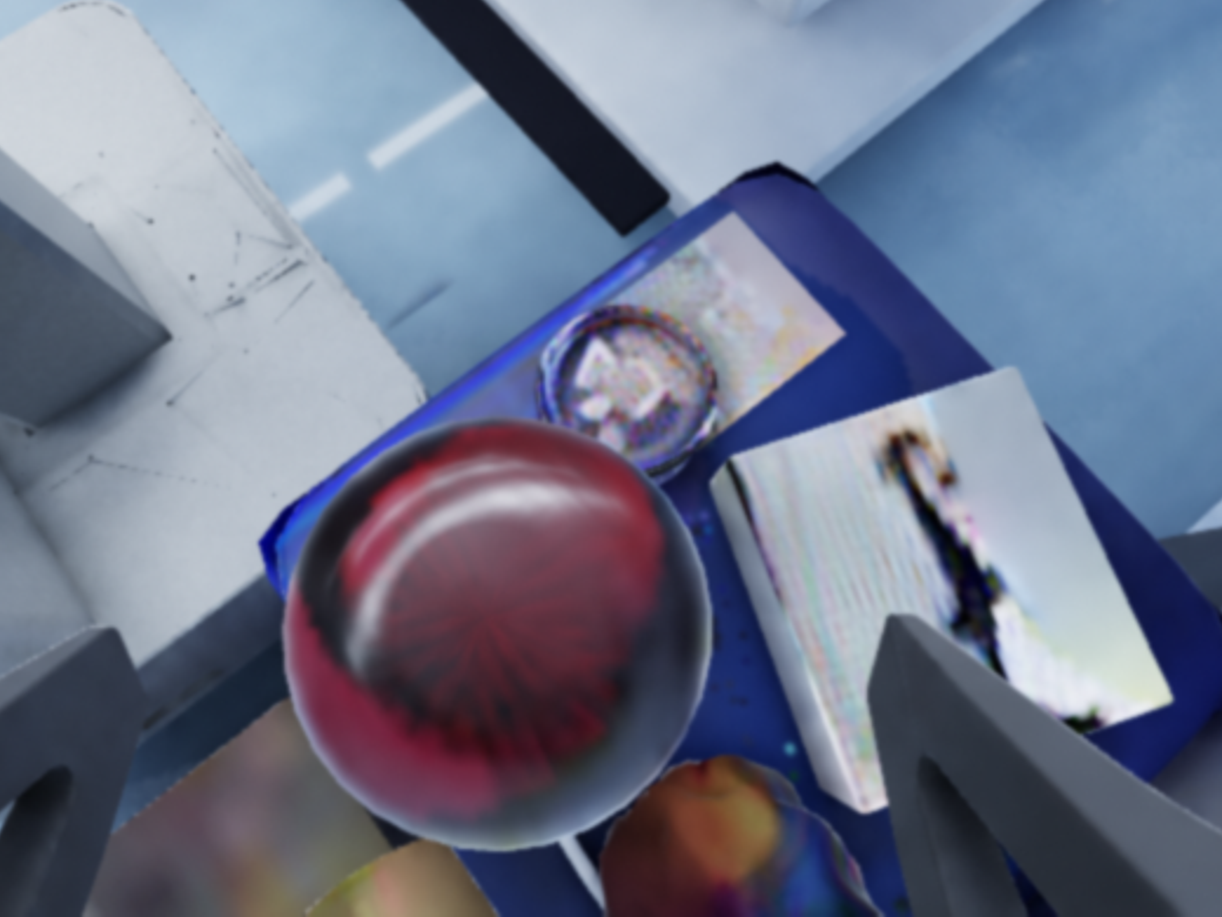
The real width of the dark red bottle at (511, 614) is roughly 6.4 cm.
